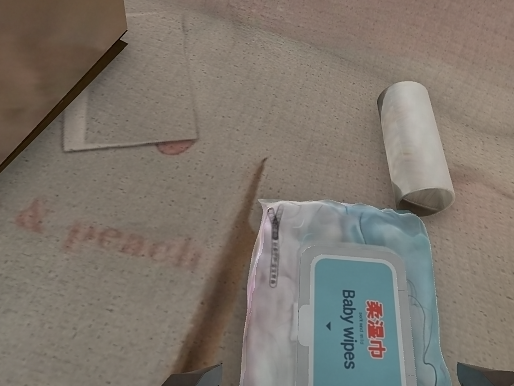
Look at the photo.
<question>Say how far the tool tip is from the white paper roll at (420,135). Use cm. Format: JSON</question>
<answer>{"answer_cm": 18.0}</answer>
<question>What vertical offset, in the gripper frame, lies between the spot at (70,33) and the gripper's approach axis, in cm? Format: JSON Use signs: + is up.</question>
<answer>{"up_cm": 18.5}</answer>
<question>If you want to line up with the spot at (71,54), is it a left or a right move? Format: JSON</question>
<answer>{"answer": "left"}</answer>
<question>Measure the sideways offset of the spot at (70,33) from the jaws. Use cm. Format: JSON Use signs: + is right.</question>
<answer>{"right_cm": -17.0}</answer>
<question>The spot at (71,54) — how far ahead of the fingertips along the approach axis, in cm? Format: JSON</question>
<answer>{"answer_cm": 8.7}</answer>
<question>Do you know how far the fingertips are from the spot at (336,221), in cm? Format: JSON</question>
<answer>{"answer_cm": 8.9}</answer>
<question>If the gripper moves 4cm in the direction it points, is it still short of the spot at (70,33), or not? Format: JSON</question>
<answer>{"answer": true}</answer>
